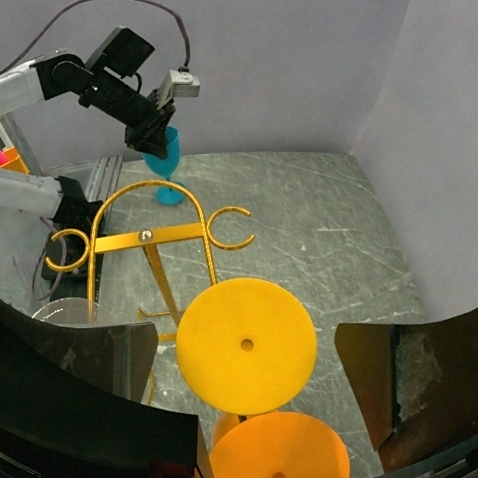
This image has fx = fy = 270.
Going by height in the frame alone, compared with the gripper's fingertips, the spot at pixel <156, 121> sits higher.
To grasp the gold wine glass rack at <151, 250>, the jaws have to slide left.
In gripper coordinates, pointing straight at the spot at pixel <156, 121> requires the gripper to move up.
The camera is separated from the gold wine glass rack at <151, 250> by 17.5cm.
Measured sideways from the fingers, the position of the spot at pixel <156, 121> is 12.9cm to the left.
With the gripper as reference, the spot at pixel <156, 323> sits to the left.
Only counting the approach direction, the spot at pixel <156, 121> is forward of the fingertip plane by 34.2cm.
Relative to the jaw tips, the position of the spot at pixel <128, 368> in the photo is lower.
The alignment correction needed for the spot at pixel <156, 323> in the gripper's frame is 15.1cm to the left and 26.1cm down.
